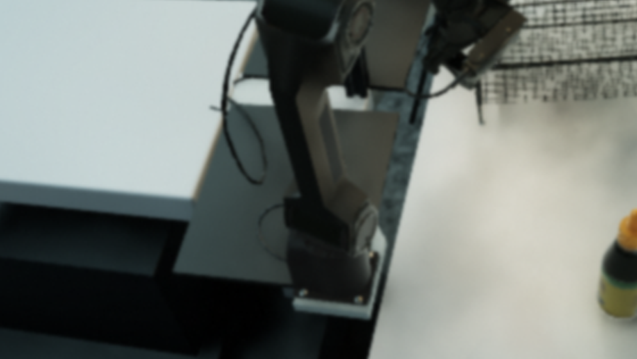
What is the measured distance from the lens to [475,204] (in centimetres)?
127.2

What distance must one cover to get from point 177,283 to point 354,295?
543mm

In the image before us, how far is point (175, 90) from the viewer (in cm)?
147.0

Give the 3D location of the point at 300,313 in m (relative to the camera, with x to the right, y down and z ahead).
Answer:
(-0.034, 0.258, 1.859)

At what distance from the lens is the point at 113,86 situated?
1497mm

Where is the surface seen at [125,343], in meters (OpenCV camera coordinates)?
(-0.362, 0.308, 1.796)

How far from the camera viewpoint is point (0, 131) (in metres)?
1.476

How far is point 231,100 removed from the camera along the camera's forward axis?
4.685ft

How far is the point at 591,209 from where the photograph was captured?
4.065 feet

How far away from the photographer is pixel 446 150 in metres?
1.335

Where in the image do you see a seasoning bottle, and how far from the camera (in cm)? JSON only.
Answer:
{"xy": [636, 272], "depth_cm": 105.9}

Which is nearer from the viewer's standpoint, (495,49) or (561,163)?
(495,49)

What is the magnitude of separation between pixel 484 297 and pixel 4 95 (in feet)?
2.706

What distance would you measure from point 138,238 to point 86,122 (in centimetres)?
24.1

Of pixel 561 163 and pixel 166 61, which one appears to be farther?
pixel 166 61

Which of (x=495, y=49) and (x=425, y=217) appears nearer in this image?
(x=495, y=49)

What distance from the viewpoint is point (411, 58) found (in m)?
1.423

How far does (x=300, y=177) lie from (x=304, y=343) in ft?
2.769
